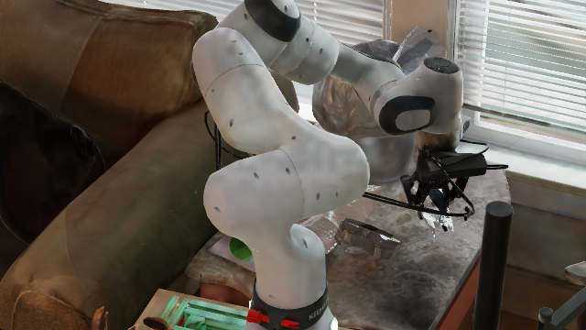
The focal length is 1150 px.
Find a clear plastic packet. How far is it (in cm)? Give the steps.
Pixel: (369, 233)
Edges: (338, 229), (395, 247)
Size in the image = √((395 - 338)² + (247 - 229)²) = 60 px
Real size ≈ 12.7 cm
Depth = focal length × real size / size in the image = 1150 × 12.7 / 60 = 243.4 cm
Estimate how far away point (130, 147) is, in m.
2.711
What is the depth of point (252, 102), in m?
1.719
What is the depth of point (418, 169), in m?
2.192
